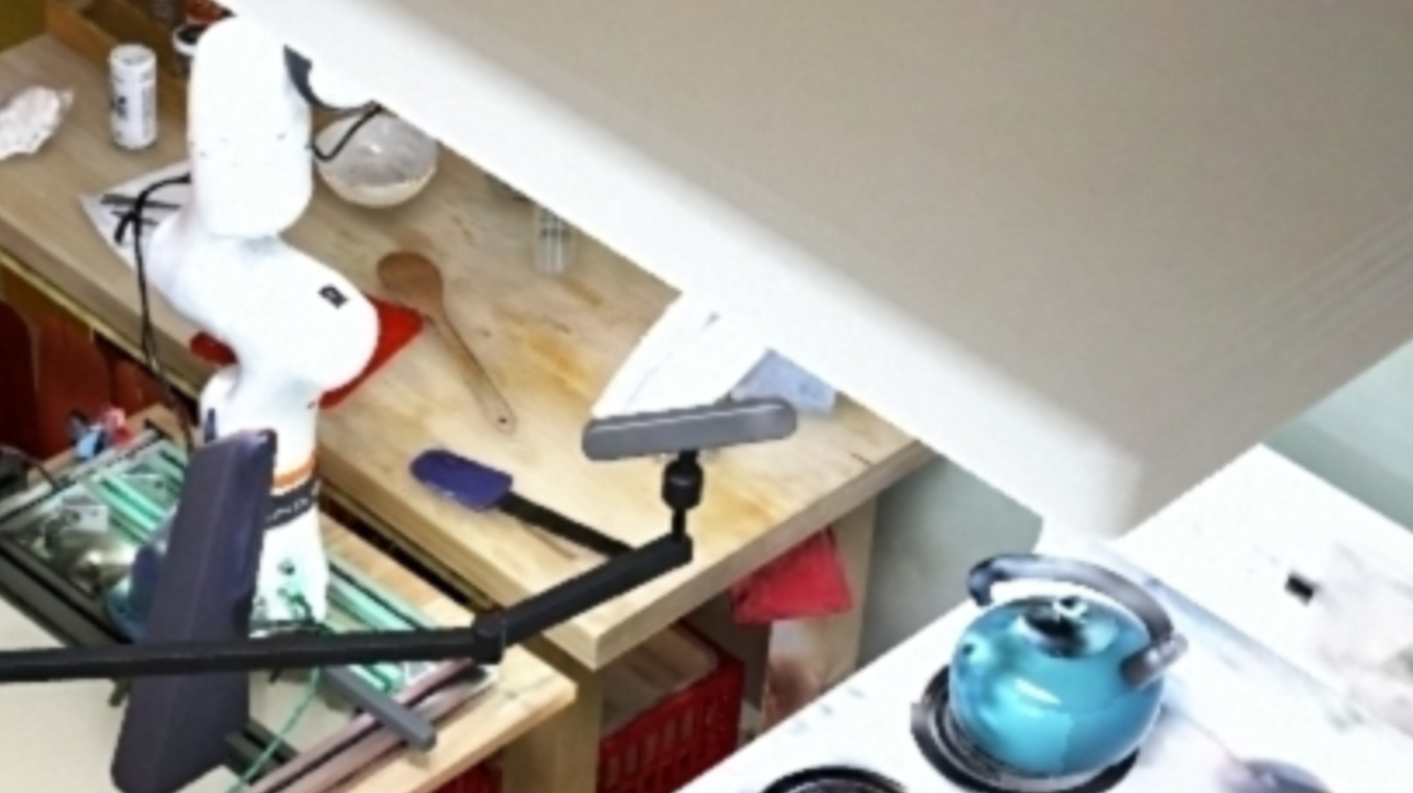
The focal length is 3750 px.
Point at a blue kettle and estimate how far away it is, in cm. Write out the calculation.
Location: (1009, 725)
Edge pixels: (1044, 771), (1088, 561)
Apparent span = √((1088 - 1044)² + (771 - 561)²) = 215 px
True span ≈ 20.4 cm
Distance from the camera = focal length × true span / apparent span = 3750 × 20.4 / 215 = 355.8 cm
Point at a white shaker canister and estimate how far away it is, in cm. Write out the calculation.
Location: (129, 81)
Edge pixels: (133, 45), (133, 148)
Apparent span = 148 - 45 = 103 px
True span ≈ 11.8 cm
Distance from the camera = focal length × true span / apparent span = 3750 × 11.8 / 103 = 429.6 cm
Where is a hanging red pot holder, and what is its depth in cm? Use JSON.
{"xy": [808, 593], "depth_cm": 386.9}
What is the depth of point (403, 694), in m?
3.578
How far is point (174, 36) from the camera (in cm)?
427.1
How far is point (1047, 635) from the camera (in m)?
3.472
